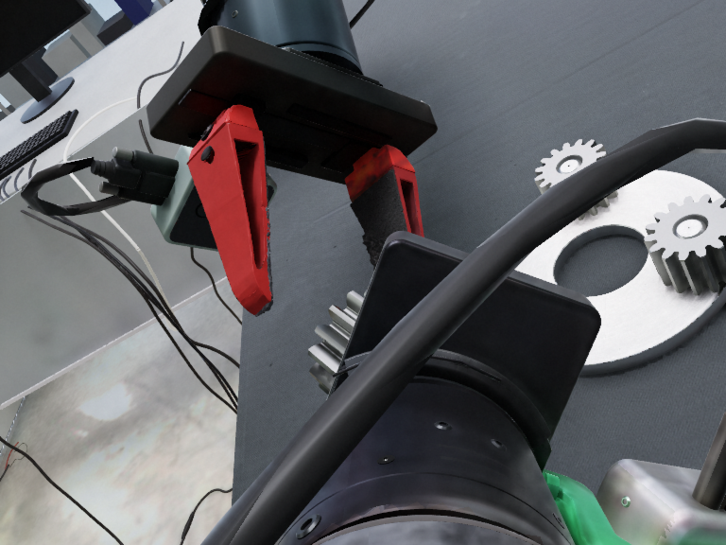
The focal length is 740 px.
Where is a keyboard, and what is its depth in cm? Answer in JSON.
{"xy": [8, 160], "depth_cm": 185.8}
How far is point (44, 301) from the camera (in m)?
1.643
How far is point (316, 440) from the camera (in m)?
0.071
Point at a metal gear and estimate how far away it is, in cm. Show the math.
Location: (663, 244)
Endpoints: (684, 197), (684, 291)
Size in pixels = 291 - 197 = 94 px
Real size ≈ 4.5 cm
Depth = focal length · real size / size in pixels = 740 · 4.5 / 94 = 35.4 cm
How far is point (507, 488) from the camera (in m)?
0.117
